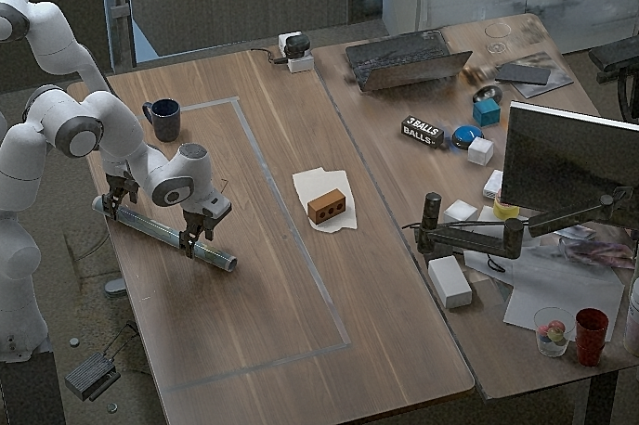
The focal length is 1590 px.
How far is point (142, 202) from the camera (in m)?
4.361
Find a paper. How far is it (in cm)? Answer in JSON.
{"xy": [479, 262], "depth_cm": 423.0}
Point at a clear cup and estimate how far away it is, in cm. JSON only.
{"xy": [559, 342], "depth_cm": 393.5}
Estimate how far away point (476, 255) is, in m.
4.248
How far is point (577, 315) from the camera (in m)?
3.908
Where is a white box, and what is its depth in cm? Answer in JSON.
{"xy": [453, 294], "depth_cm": 408.3}
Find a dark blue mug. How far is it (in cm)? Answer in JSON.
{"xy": [161, 113], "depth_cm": 456.1}
